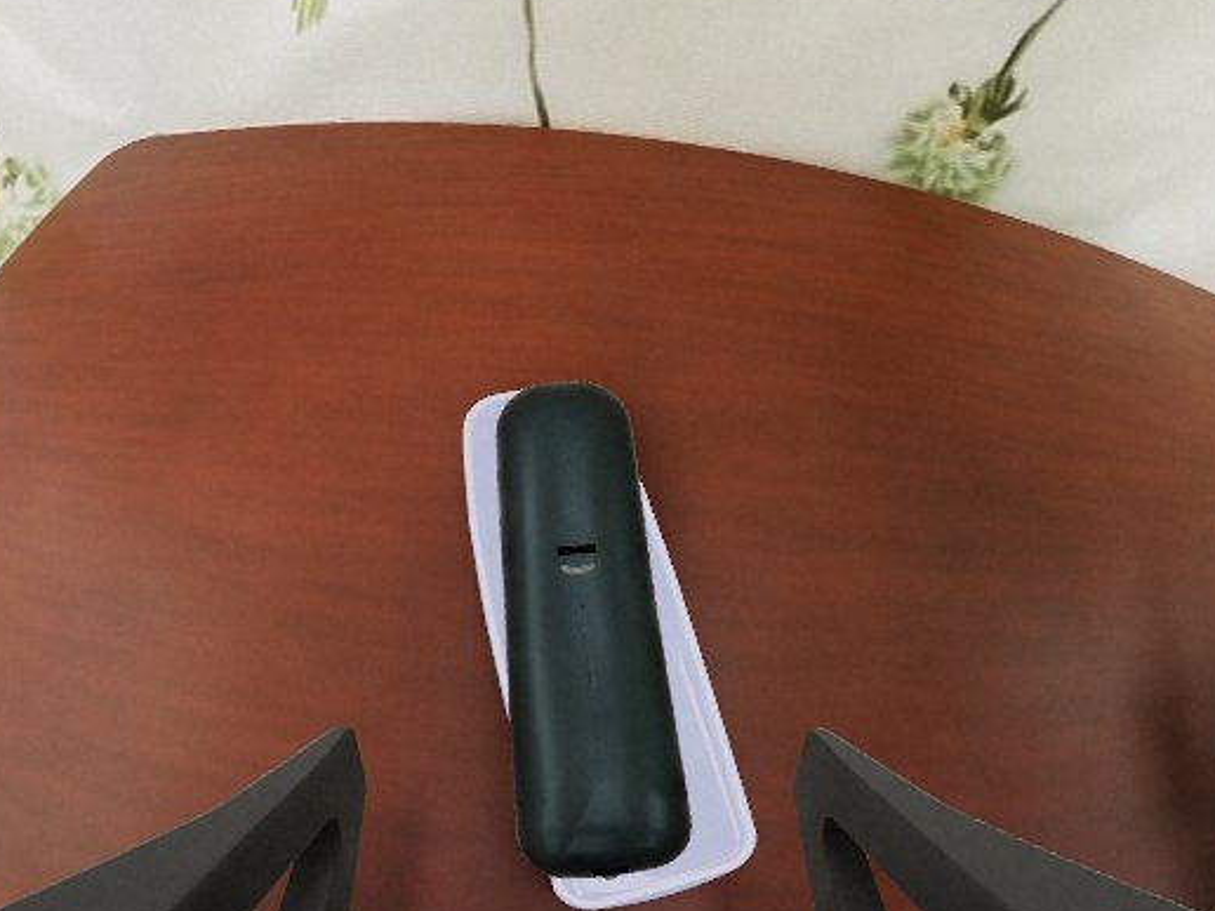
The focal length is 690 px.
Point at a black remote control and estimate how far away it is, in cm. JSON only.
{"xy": [603, 773], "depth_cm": 15.0}
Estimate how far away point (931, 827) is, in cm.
6.7
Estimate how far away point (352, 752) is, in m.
0.098
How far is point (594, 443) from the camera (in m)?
0.197
